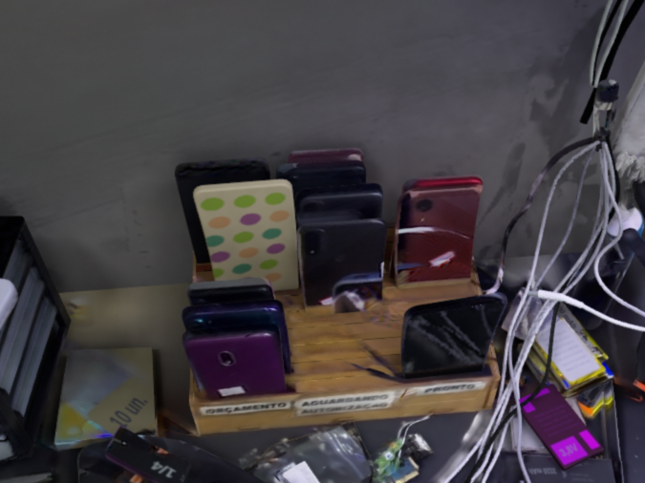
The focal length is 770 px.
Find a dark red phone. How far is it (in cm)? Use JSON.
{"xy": [439, 252], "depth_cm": 73.2}
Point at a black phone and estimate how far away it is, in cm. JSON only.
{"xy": [330, 266], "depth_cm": 69.3}
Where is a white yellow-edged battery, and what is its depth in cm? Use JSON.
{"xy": [571, 348], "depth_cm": 76.2}
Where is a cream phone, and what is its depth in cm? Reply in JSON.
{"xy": [236, 219], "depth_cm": 67.8}
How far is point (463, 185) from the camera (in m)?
0.683
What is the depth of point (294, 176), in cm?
69.9
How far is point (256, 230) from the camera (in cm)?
69.1
